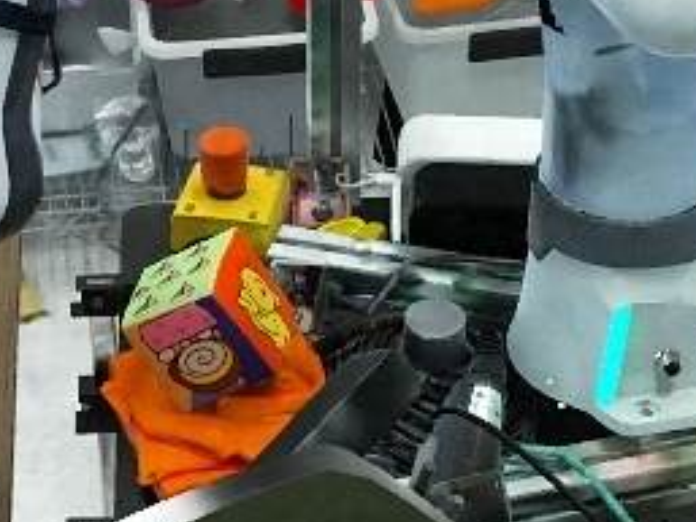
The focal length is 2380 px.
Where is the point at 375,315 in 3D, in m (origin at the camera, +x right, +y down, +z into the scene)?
(0.018, 0.037, 1.612)

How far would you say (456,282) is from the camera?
5.508ft

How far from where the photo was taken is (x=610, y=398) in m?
1.521

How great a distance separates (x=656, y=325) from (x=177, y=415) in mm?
333

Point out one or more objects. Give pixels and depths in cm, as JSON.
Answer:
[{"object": "colourful soft cube", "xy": [177, 309], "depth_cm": 156.0}]

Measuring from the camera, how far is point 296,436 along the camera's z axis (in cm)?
114.7

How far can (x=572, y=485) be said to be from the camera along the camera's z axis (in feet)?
4.948

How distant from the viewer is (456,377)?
1.552m

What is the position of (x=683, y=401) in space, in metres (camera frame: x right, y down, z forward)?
(0.216, 0.091, 1.526)

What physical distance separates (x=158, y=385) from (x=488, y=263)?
0.250m

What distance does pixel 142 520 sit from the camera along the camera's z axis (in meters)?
1.052

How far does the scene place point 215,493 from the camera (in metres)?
1.066

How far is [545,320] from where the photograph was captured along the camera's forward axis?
1.533 metres
